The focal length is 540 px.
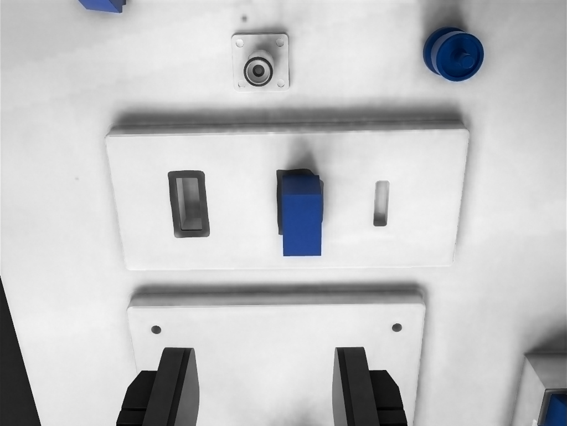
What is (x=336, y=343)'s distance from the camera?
0.205 meters

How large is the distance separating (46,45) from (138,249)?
2.83 inches

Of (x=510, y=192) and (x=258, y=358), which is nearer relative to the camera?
(x=510, y=192)

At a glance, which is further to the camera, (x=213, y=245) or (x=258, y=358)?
(x=258, y=358)

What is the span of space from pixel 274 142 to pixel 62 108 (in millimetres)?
71

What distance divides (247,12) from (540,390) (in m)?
0.171

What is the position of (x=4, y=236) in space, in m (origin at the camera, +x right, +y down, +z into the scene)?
(-0.102, 0.009, 0.196)

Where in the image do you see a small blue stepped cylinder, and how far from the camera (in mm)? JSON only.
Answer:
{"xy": [463, 60], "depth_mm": 148}

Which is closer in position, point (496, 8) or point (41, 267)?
point (496, 8)

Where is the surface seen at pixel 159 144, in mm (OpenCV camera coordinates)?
(-40, -22, 173)

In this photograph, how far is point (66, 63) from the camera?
170 mm

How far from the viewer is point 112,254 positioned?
19.9cm

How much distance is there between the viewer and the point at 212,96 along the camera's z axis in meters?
0.174

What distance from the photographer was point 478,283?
203mm

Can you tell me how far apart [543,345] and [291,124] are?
0.135m

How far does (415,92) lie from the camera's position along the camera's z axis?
0.173 m

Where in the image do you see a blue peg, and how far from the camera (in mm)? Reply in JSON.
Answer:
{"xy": [307, 209], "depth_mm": 163}

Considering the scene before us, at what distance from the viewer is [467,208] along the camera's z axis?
0.190 meters

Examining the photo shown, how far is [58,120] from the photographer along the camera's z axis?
0.584ft
